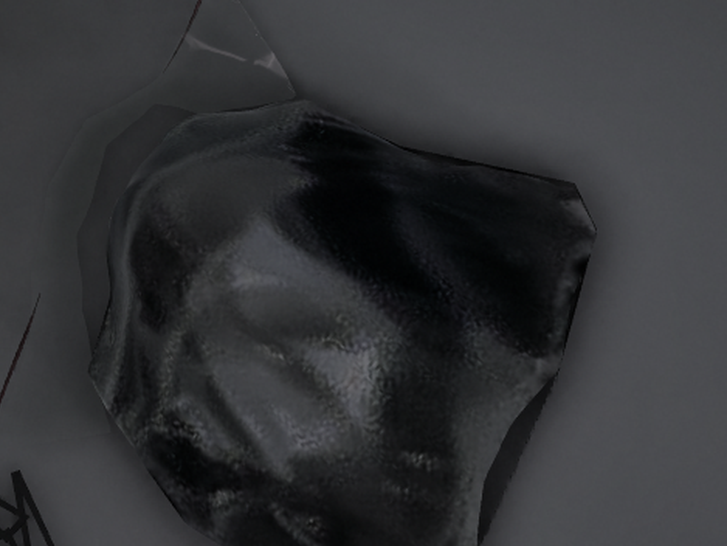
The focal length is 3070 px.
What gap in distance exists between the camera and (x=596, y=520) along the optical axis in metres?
0.66

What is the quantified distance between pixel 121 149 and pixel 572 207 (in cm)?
10.2

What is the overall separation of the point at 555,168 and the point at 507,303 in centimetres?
4.2

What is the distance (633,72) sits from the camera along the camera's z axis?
690 millimetres

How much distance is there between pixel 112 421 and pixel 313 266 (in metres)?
0.06

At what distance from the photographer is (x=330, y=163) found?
0.66m

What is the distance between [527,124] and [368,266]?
0.06m

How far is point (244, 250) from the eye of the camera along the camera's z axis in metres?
0.64

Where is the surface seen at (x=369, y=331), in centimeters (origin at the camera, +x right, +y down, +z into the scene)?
(0.1, 1.2, 64.2)

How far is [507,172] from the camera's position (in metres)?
0.68

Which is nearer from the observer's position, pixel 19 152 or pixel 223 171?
pixel 223 171

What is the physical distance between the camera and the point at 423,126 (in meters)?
0.69

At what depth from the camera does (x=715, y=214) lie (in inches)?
26.76

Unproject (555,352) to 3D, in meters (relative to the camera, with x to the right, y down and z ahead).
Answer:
(0.041, 0.017, 0.657)

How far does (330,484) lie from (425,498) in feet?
0.07

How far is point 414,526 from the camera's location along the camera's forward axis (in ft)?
2.12

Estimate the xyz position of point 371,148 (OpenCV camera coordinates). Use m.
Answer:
(0.002, -0.027, 0.670)

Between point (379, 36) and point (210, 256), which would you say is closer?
point (210, 256)

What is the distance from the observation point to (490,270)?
2.153ft
